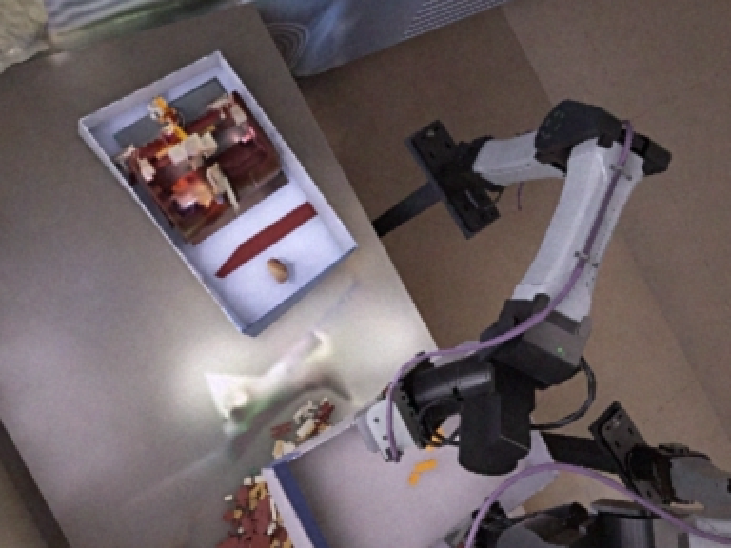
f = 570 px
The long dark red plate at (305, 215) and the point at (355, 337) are twenty-one centimetres apart.
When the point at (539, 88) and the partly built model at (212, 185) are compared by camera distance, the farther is the point at (539, 88).
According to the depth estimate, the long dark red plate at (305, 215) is ninety-two centimetres from the camera.
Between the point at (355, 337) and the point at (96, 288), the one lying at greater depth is the point at (355, 337).
